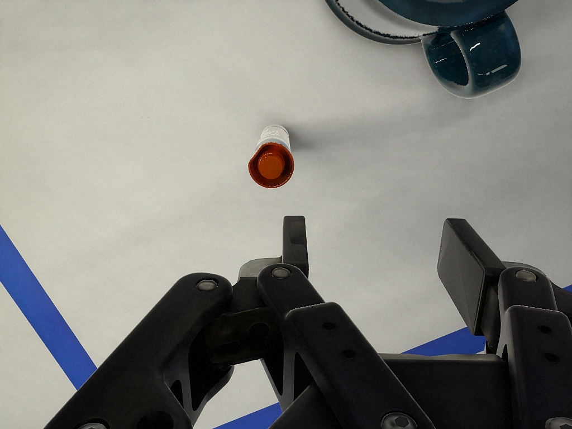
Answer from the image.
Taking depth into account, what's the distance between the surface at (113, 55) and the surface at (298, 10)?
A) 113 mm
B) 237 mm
A) 113 mm
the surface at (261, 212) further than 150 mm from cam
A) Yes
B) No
A) Yes
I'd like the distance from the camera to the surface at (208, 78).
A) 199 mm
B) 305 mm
B) 305 mm
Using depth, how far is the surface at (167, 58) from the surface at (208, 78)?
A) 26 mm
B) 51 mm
A) 26 mm
